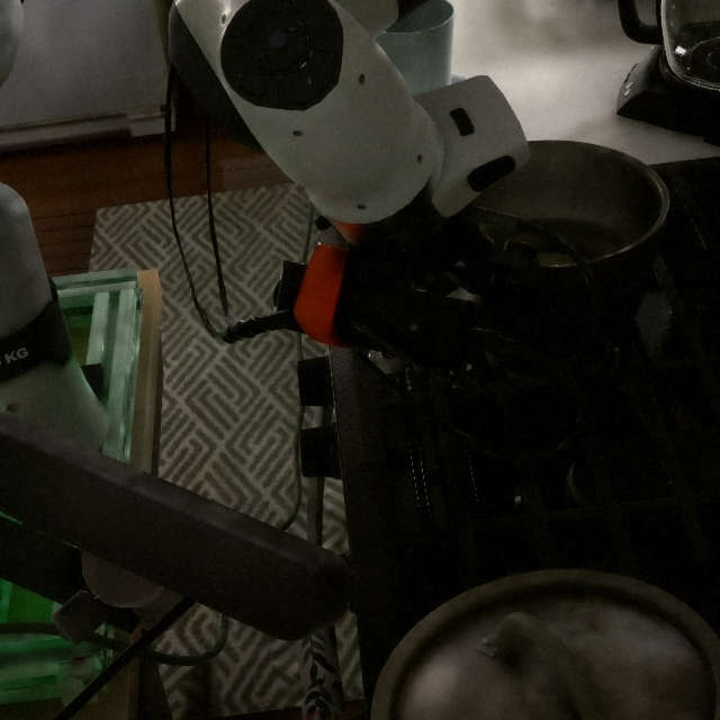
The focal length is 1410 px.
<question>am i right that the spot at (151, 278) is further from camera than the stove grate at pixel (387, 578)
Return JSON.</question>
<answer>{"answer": true}</answer>
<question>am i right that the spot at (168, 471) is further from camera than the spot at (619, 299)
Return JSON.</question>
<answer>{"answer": true}</answer>
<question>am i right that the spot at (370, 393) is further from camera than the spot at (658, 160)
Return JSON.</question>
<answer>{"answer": false}</answer>
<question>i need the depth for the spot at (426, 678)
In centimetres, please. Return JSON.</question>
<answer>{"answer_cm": 79.3}</answer>
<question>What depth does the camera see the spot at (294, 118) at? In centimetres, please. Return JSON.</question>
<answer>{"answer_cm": 74.3}</answer>
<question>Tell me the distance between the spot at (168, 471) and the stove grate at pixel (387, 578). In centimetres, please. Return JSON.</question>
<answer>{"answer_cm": 156.7}</answer>
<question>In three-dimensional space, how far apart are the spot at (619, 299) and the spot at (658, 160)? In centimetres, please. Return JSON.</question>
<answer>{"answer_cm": 35.7}</answer>
